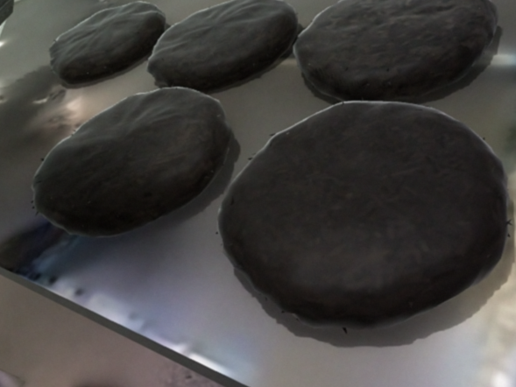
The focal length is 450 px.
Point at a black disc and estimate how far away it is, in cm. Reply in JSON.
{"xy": [216, 42], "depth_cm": 56.3}
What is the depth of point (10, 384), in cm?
109.0
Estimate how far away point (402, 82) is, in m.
0.414
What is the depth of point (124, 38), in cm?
66.7
